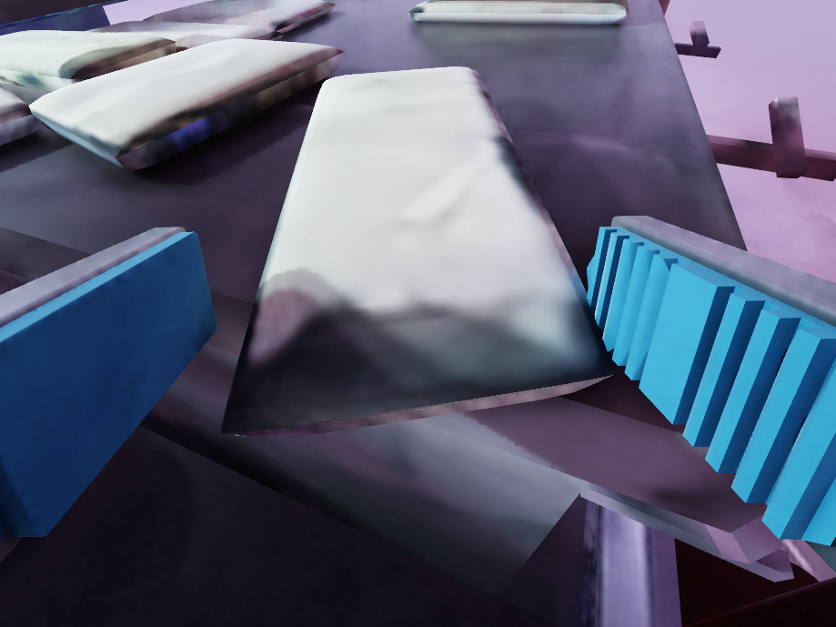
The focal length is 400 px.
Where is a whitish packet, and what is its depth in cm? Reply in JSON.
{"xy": [619, 15], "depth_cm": 29.8}
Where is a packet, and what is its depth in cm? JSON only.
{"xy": [481, 277], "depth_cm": 7.9}
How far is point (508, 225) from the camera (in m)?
0.09
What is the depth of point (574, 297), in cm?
7.6
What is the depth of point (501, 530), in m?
0.18
